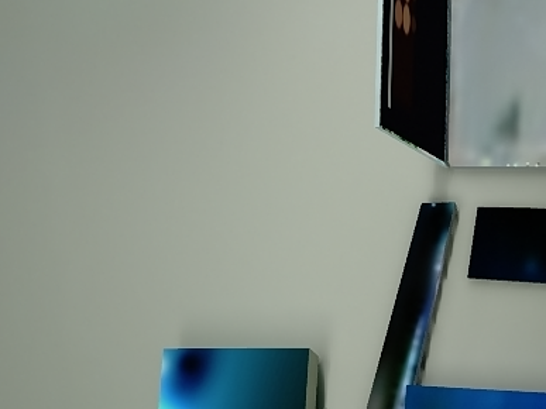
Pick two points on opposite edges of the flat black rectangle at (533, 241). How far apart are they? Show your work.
Actual size ≈ 9.8 cm
Edge pixels: (532, 283), (535, 207)
Size in pixels = √((535 - 532)² + (283 - 207)²) = 76 px
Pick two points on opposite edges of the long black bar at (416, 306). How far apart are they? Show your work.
Actual size ≈ 5.0 cm
Edge pixels: (395, 301), (432, 311)
Size in pixels = √((432 - 395)² + (311 - 301)²) = 38 px
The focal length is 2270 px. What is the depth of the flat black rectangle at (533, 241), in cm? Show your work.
Distance = focal length × actual size / size in pixels = 2270 × 9.8 / 76 = 292.7 cm
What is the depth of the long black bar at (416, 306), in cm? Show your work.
Distance = focal length × actual size / size in pixels = 2270 × 5.0 / 38 = 298.7 cm
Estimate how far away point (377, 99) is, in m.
2.718
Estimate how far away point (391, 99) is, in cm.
275.2
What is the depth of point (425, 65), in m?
2.873
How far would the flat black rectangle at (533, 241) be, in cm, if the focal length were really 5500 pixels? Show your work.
Distance = focal length × actual size / size in pixels = 5500 × 9.8 / 76 = 709.2 cm
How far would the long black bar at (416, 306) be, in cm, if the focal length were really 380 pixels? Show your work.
Distance = focal length × actual size / size in pixels = 380 × 5.0 / 38 = 50.0 cm
